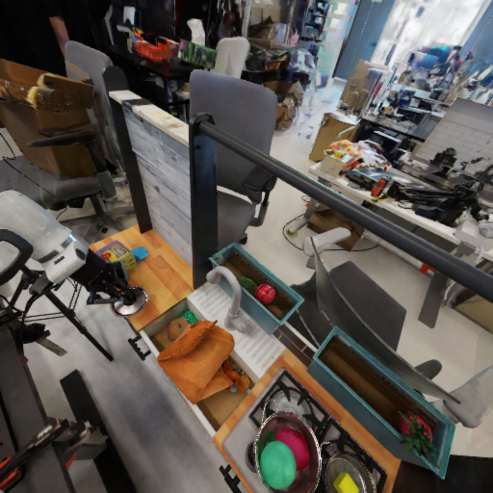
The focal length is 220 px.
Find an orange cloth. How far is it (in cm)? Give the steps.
Location: (186, 364)
Edge pixels: (182, 333), (226, 387)
Span in the image = √((226 - 182)² + (387 - 333)²) = 70 px
Physical span ≈ 18.5 cm
Depth = focal length · physical span / span in the image = 220 · 18.5 / 70 = 58.1 cm
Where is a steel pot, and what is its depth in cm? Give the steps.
Location: (306, 478)
Edge pixels: (253, 445), (318, 445)
Span in the image = 318 - 253 = 65 px
Physical span ≈ 13.0 cm
Depth = focal length · physical span / span in the image = 220 · 13.0 / 65 = 44.0 cm
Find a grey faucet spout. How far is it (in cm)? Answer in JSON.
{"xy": [216, 275], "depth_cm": 57.7}
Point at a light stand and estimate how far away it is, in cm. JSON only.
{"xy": [64, 310], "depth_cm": 93.8}
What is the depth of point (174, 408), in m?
0.97
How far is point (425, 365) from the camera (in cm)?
89.4
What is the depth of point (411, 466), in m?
0.47
